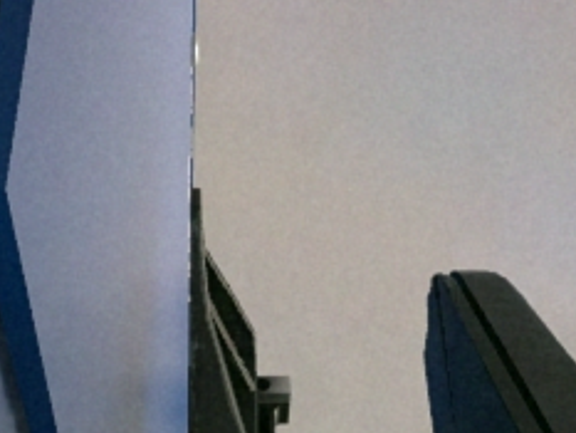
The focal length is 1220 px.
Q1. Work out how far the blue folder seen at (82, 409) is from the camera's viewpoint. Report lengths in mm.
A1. 51

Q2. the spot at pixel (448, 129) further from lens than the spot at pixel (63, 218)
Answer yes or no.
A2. Yes

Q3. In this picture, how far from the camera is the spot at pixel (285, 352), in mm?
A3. 690

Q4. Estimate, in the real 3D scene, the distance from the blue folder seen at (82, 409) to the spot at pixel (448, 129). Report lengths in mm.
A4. 626

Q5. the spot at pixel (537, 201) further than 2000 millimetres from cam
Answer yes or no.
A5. No

